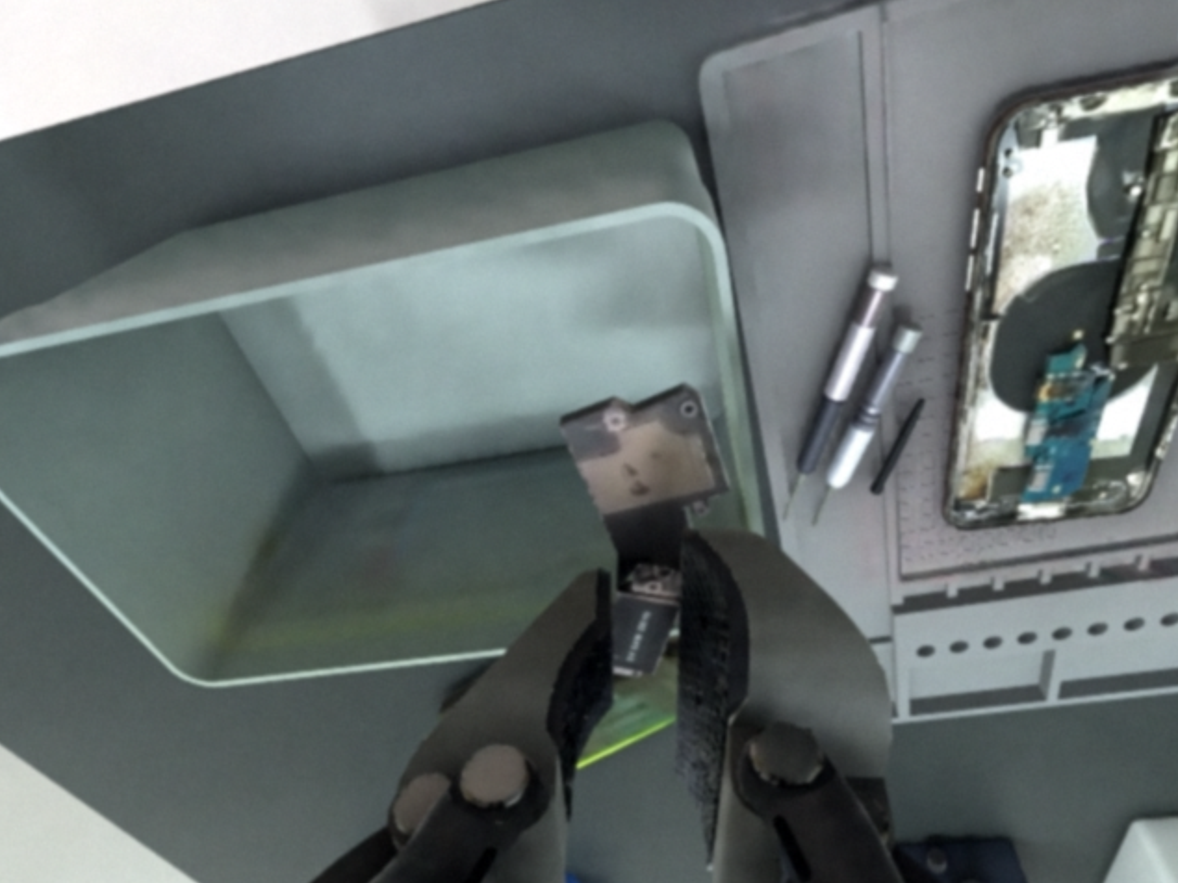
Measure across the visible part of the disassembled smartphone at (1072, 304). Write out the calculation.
Actual size ≈ 14.3 cm
Endpoints: (996, 528), (1153, 72)
Size in the image = sqrt((1153 - 996)^2 + (528 - 72)^2) = 482 px
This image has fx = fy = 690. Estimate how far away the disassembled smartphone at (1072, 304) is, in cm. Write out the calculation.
Distance = focal length * actual size / size in the image = 690 * 14.3 / 482 = 20.5 cm
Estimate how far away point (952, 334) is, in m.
0.215
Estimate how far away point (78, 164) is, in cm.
19.6
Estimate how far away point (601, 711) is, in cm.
11.8
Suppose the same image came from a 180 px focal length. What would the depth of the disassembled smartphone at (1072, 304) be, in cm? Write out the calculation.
Distance = focal length * actual size / size in the image = 180 * 14.3 / 482 = 5.3 cm
